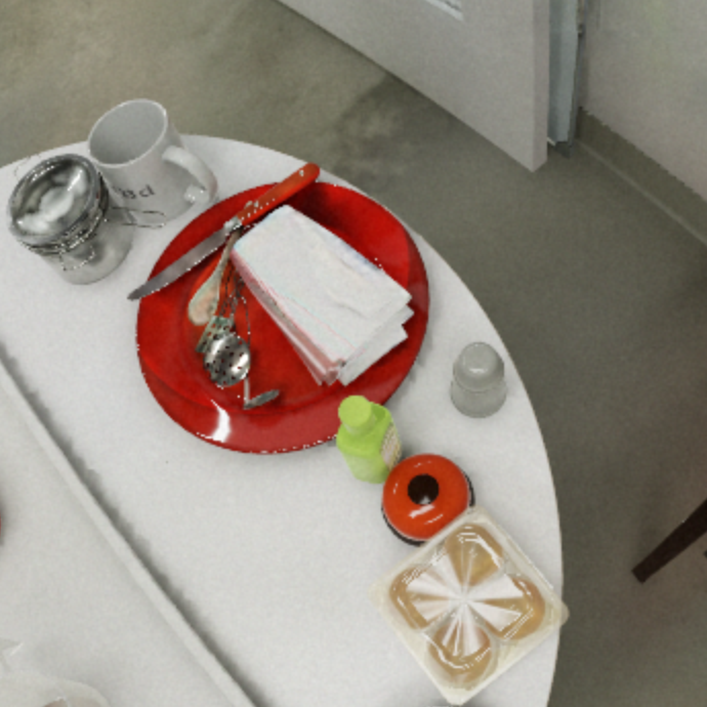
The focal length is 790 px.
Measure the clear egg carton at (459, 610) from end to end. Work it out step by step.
Physical size ≈ 10.7 cm
Opposite edges: (408, 651), (528, 556)
Size in pixels = sqrt((528 - 408)^2 + (651 - 556)^2) = 153 px
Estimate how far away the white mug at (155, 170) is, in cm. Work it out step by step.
Physical size ≈ 12.4 cm
Opposite edges: (109, 110), (186, 211)
Size in pixels = sqrt((186 - 109)^2 + (211 - 110)^2) = 127 px
Distance = focal length * physical size / size in pixels = 790 * 12.4 / 127 = 77.1 cm
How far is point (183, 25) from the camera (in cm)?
195.7
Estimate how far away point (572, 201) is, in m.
1.48
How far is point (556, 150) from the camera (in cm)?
152.5
